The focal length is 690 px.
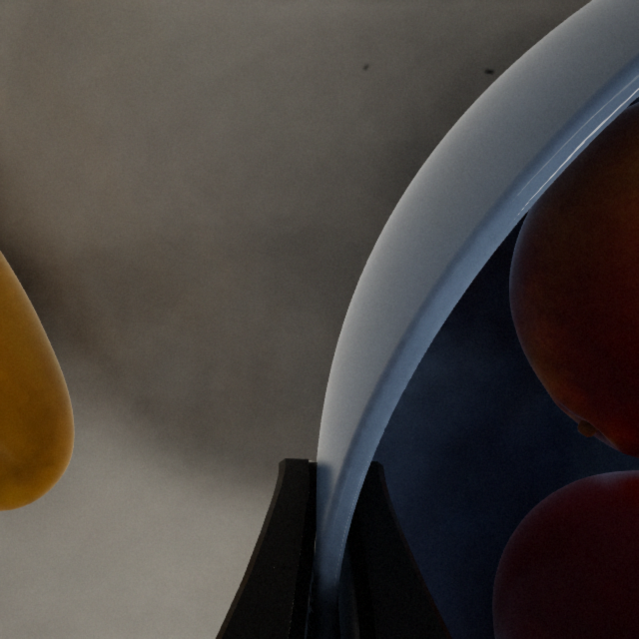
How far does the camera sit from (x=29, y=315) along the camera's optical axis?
0.492 ft

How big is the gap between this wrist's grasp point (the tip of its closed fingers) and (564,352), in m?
0.05

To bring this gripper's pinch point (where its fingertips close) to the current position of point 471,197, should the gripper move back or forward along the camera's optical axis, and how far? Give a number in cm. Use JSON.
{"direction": "back", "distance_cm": 3.8}

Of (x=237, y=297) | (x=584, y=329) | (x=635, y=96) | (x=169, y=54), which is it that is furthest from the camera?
(x=237, y=297)

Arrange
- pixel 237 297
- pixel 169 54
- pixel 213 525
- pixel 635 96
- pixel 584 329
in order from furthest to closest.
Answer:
1. pixel 213 525
2. pixel 237 297
3. pixel 169 54
4. pixel 584 329
5. pixel 635 96

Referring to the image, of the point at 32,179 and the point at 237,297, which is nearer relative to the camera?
the point at 32,179

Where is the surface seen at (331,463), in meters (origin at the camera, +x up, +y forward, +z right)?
(-0.019, 0.090, 0.002)

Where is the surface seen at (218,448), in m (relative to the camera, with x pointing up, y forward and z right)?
(-0.039, 0.208, -0.030)

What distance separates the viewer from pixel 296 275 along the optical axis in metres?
0.19

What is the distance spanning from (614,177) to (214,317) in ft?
0.35

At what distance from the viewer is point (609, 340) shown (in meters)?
0.12

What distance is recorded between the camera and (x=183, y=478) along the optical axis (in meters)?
0.21

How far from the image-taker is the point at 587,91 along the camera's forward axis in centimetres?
6.9

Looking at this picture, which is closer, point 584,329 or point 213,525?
point 584,329

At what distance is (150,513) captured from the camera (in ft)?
0.70

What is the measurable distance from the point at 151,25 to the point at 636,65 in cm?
12.1

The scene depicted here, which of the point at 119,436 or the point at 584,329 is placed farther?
the point at 119,436

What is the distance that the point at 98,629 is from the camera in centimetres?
23.1

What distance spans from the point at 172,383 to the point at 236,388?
0.02 meters

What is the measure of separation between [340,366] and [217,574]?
0.15m

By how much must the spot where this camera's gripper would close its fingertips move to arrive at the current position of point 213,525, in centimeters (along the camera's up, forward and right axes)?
(-3.6, 10.4, -3.5)

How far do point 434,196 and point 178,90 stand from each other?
0.313 ft

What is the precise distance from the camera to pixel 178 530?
0.718 feet

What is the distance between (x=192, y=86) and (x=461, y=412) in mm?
109

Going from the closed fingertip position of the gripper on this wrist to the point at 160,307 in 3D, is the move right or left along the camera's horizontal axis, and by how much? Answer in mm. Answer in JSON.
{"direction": "left", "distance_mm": 44}

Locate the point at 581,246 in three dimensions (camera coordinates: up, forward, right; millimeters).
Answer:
(13, 125, 47)

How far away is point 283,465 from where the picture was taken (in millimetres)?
109
